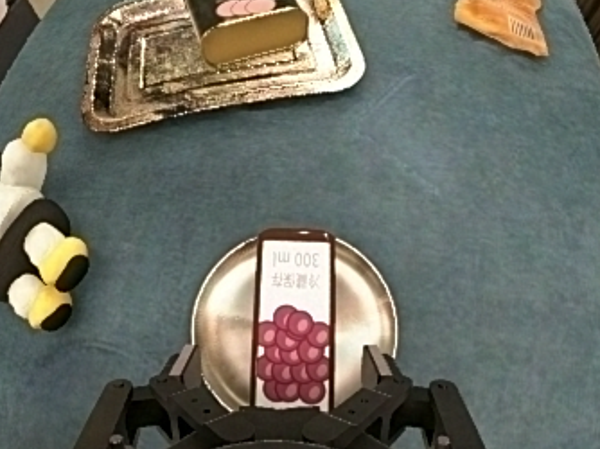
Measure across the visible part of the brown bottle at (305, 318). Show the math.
Actual size ≈ 4.7 cm
Edge pixels: (253, 317), (335, 320)
Size in pixels = sqrt((335 - 253)^2 + (320 - 317)^2) = 82 px
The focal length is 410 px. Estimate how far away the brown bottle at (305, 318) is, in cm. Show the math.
Depth = focal length * actual size / size in pixels = 410 * 4.7 / 82 = 23.5 cm
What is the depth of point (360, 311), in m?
0.285
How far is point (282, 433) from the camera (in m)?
0.133
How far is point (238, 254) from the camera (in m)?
0.288
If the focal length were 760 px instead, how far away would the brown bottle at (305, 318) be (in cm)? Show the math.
Depth = focal length * actual size / size in pixels = 760 * 4.7 / 82 = 43.6 cm
